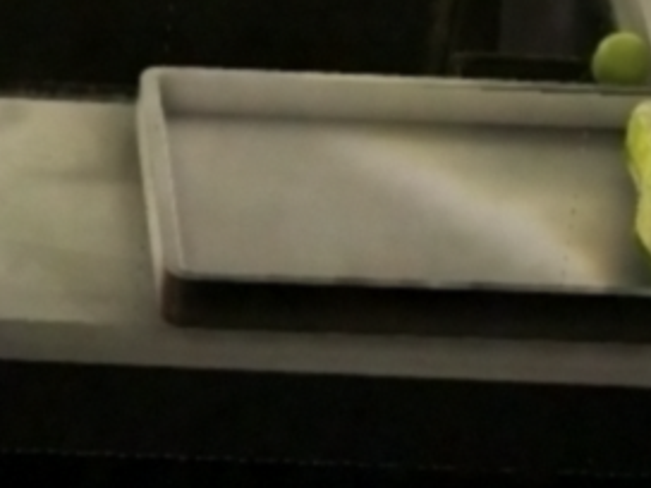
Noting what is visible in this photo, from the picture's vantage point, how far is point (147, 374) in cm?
233.2

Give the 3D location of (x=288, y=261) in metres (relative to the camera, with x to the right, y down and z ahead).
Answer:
(-0.013, 0.006, 2.385)

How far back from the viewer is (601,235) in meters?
2.423

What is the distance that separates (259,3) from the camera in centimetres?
292.4

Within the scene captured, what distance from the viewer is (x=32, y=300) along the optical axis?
2.359 meters

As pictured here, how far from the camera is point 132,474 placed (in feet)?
7.925

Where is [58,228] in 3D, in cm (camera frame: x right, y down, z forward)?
(-9.2, -0.5, 240.1)

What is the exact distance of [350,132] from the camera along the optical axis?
2.464 meters

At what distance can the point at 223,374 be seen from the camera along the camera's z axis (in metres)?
2.335

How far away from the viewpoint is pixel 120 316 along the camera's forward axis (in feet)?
7.730

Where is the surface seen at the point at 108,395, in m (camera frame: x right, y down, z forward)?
(-0.073, 0.051, 2.335)

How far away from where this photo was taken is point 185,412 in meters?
2.342
